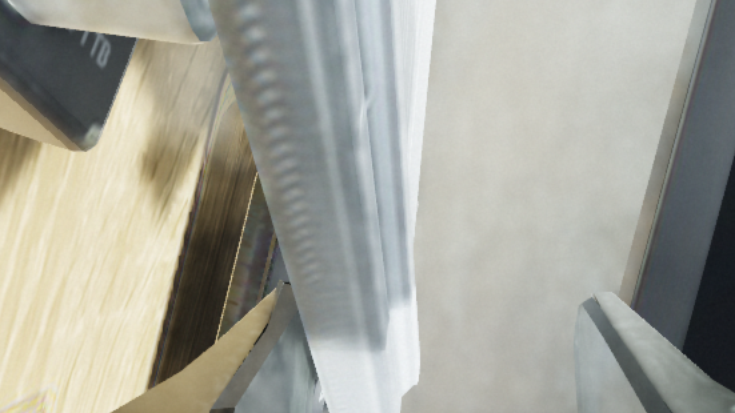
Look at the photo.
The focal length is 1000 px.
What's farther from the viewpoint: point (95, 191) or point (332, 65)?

point (95, 191)

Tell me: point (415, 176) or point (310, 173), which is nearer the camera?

point (310, 173)

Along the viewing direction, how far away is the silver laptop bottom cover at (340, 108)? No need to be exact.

3 in

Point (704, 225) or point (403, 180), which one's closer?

point (403, 180)

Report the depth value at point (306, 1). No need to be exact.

3 in

